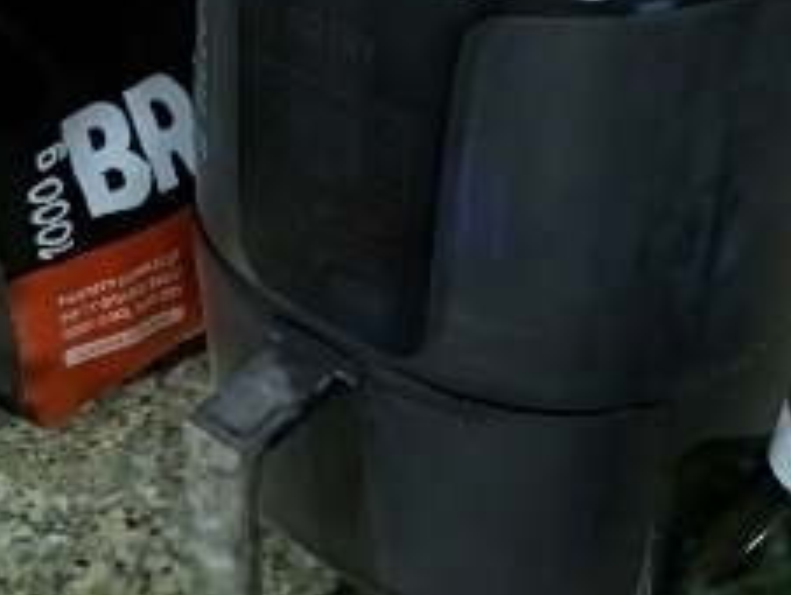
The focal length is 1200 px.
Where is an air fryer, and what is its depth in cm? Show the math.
Position in the image: (537, 516)
Endpoints: (186, 419), (661, 433)
Size in pixels = sqrt((661 - 186)^2 + (433 - 419)^2) = 475 px
Actual size: about 17.4 cm
Depth = focal length * actual size / size in pixels = 1200 * 17.4 / 475 = 44.0 cm
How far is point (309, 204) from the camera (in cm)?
42.5
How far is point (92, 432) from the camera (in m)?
0.655
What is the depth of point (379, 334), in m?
0.439
